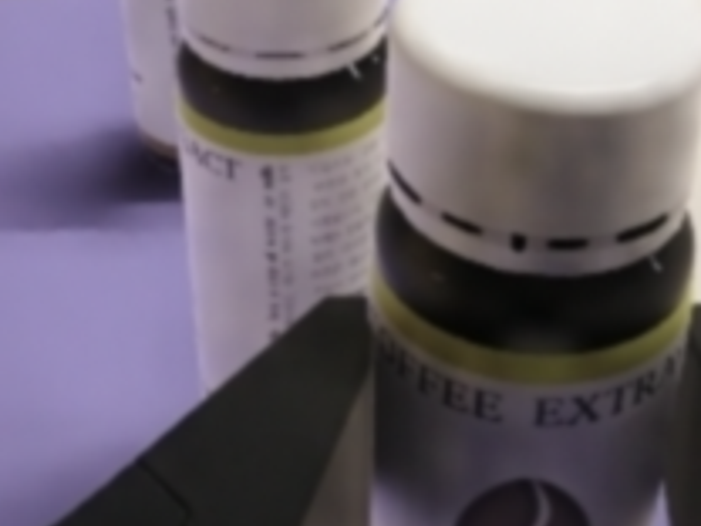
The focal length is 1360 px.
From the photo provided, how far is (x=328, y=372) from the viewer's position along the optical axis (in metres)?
0.09

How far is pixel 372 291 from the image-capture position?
0.10 metres

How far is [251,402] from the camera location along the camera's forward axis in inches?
3.38

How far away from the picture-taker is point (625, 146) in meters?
0.08

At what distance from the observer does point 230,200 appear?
0.461 feet

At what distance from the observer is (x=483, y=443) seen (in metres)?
0.10

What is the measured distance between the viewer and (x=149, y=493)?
0.07 metres

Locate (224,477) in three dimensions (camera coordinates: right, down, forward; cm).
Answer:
(-0.7, 1.1, 7.6)

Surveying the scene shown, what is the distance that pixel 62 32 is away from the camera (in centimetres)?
26.1

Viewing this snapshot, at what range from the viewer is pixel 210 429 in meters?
0.08

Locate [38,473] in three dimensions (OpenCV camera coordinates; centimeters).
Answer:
(-4.0, 2.7, 18.0)
